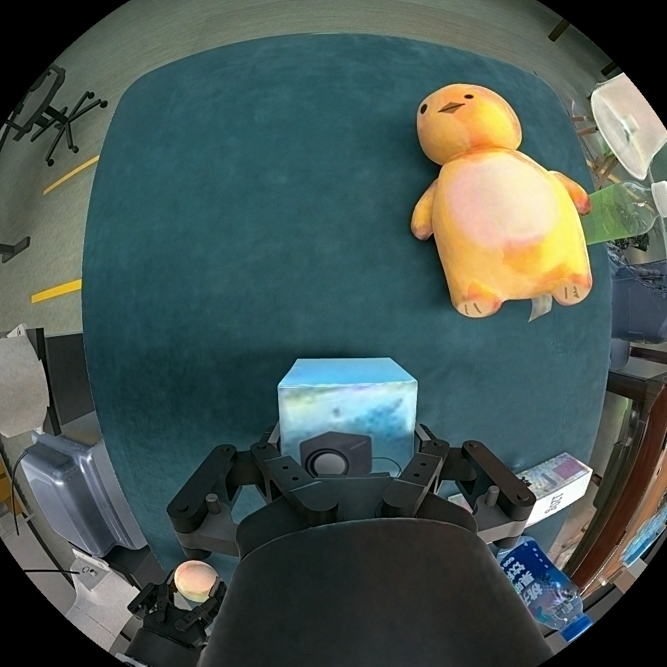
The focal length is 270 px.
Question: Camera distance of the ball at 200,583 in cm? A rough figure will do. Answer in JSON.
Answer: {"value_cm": 20}

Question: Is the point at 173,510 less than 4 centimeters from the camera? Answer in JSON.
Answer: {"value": false}

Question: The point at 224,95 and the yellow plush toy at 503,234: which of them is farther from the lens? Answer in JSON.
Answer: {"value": "point at 224,95"}

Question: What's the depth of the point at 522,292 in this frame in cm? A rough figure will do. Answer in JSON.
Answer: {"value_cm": 16}

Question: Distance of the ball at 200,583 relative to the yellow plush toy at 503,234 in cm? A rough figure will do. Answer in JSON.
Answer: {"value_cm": 46}

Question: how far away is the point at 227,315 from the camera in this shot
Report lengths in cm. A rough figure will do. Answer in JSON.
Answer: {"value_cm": 24}

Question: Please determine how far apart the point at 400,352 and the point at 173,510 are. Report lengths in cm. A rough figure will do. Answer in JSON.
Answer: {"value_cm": 21}

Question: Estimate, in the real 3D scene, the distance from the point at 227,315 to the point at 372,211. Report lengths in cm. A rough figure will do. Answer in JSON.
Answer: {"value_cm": 16}

